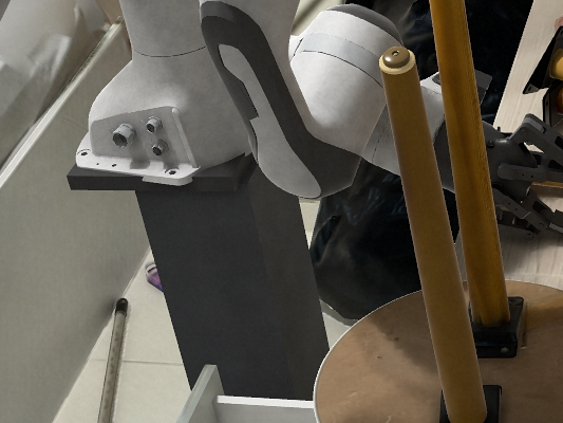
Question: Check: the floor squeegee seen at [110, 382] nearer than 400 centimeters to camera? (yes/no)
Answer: Yes.

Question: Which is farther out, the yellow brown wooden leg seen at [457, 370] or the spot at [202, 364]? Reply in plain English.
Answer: Of the yellow brown wooden leg seen at [457, 370] and the spot at [202, 364], the more distant from the viewpoint is the spot at [202, 364].

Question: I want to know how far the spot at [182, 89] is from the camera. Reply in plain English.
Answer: Along the camera's viewing axis, the spot at [182, 89] is 157 centimeters out.

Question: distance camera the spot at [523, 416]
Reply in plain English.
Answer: Along the camera's viewing axis, the spot at [523, 416] is 119 centimeters out.

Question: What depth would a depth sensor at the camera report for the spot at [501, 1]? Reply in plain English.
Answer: As far as I can tell, the spot at [501, 1] is 220 centimeters from the camera.

